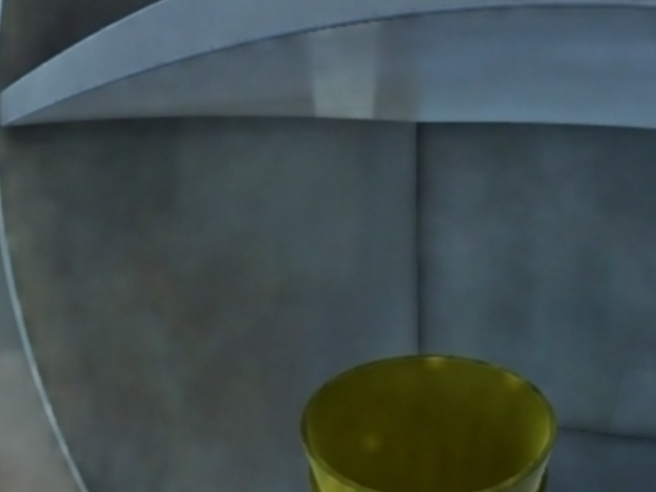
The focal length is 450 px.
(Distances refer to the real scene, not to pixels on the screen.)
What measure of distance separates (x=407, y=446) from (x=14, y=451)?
158 millimetres

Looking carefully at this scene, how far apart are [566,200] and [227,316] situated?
223mm

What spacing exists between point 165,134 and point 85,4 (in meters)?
0.05

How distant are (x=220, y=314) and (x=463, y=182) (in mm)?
202

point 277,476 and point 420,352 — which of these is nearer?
point 277,476

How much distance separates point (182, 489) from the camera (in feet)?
0.52

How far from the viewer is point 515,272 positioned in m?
0.30

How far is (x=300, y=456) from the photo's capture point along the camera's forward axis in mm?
225

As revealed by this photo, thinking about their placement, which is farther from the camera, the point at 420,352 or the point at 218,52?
the point at 420,352

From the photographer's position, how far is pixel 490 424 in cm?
15.0

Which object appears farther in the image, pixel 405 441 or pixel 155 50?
pixel 405 441

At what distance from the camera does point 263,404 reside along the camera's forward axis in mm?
199

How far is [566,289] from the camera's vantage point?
27.7cm

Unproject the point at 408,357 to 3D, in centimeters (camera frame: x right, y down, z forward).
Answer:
(2.9, 4.2, 16.2)

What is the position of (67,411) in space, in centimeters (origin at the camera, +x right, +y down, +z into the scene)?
(-8.3, 5.0, 11.9)

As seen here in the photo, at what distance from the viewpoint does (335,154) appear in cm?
23.1

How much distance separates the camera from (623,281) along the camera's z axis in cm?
25.2

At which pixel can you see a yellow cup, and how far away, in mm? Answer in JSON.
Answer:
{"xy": [445, 484], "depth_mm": 165}
